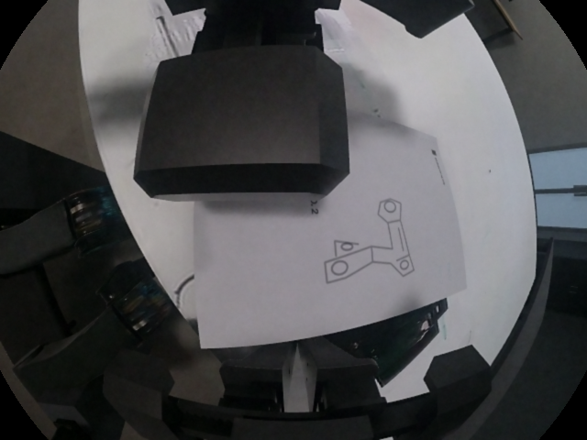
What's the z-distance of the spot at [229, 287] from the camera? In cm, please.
That's 10.3 cm.

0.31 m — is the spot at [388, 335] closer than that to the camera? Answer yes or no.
Yes.

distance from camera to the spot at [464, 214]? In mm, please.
Roughly 232 mm from the viewpoint.

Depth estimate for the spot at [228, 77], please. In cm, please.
Roughly 4.6 cm.

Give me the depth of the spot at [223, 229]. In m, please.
It's 0.106 m away.

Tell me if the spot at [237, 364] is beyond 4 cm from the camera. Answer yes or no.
Yes.

